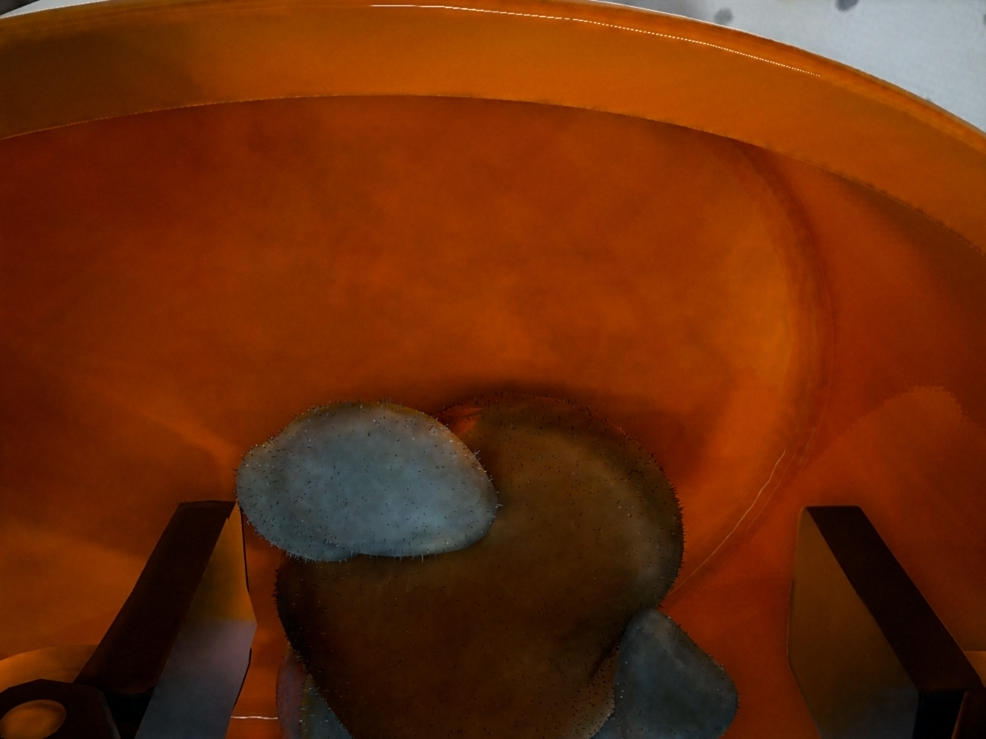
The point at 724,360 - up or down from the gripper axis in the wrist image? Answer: In the picture, up.
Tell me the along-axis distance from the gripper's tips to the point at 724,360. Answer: Around 6 millimetres to go.
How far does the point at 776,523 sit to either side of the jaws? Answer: Looks like 36 millimetres right.
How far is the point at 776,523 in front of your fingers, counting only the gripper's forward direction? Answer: The point at 776,523 is 16 millimetres ahead.
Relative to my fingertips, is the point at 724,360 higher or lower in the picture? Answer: In the picture, the point at 724,360 appears higher than the fingertips.
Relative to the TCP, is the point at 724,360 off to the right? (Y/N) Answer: Y
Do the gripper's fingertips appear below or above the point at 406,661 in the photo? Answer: The gripper's fingertips appear above the point at 406,661 in the photo.
